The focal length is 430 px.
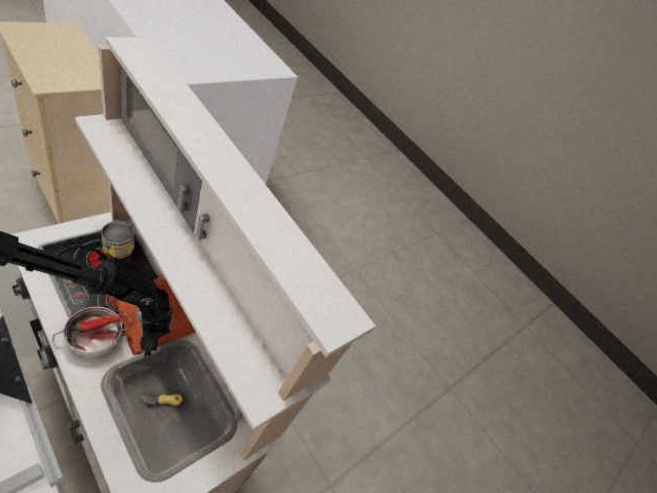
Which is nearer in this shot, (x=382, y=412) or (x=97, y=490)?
(x=97, y=490)

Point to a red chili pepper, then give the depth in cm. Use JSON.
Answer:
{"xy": [97, 321], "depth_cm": 81.2}

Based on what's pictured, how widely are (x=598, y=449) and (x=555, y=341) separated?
1.557 ft

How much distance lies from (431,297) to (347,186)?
72.8cm

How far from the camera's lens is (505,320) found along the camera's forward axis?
199.8cm

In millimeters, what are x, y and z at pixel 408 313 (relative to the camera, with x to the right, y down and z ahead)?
(337, 285, 1830)

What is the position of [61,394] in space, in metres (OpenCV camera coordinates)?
(-0.757, 0.419, 1.210)

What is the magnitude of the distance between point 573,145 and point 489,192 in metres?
0.47

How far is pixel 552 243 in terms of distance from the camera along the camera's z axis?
2126 mm

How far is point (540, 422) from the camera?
169.5 centimetres

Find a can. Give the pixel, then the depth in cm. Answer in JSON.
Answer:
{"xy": [117, 236], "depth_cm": 92.7}

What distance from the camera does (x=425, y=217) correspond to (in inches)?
90.88

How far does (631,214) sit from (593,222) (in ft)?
0.49

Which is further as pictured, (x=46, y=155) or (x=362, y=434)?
(x=362, y=434)

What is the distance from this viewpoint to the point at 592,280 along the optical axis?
6.673 feet

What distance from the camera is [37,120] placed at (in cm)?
117.1

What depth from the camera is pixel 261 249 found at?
0.53 m

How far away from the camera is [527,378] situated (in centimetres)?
181.7

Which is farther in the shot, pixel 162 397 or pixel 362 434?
pixel 362 434

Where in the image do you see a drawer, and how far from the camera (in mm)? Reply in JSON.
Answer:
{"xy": [44, 183], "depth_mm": 1411}

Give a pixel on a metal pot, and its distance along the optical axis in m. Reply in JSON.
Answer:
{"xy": [100, 346], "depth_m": 0.813}
